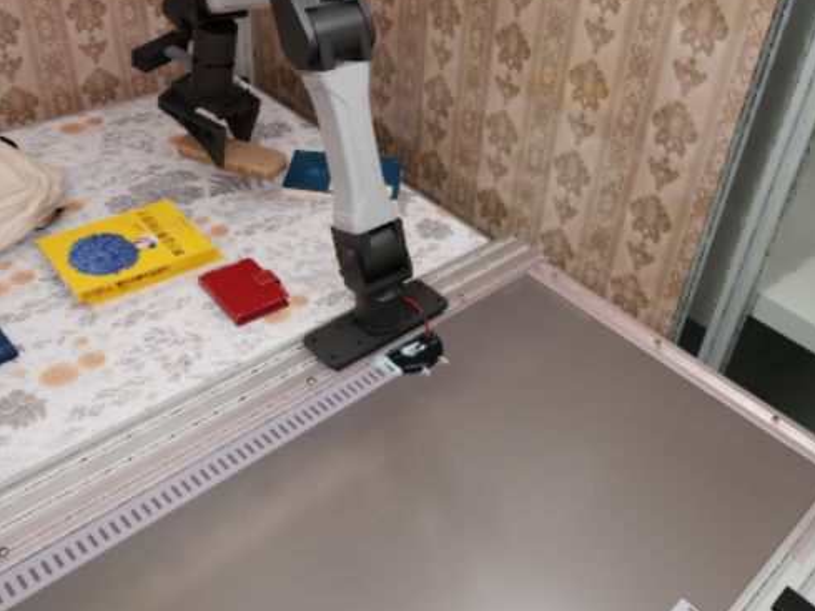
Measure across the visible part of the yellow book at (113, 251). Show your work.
Physical span ~ 18.6 cm
Edges: (56, 271), (192, 224)
Apparent span = sqrt((192 - 56)**2 + (271 - 224)**2) = 144 px
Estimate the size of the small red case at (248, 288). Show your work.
Physical span ~ 8.8 cm
Edges: (215, 302), (277, 277)
Apparent span = sqrt((277 - 215)**2 + (302 - 277)**2) = 67 px
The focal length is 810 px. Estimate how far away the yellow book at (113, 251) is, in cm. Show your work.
Depth = focal length * physical span / apparent span = 810 * 18.6 / 144 = 104.6 cm
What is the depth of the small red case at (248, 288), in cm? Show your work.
Depth = focal length * physical span / apparent span = 810 * 8.8 / 67 = 106.4 cm
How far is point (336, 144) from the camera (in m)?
0.949
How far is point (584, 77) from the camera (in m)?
1.083
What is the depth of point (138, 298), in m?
1.072
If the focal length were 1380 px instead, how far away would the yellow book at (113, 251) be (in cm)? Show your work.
Depth = focal length * physical span / apparent span = 1380 * 18.6 / 144 = 178.3 cm
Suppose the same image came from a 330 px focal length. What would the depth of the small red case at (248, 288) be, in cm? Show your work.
Depth = focal length * physical span / apparent span = 330 * 8.8 / 67 = 43.3 cm
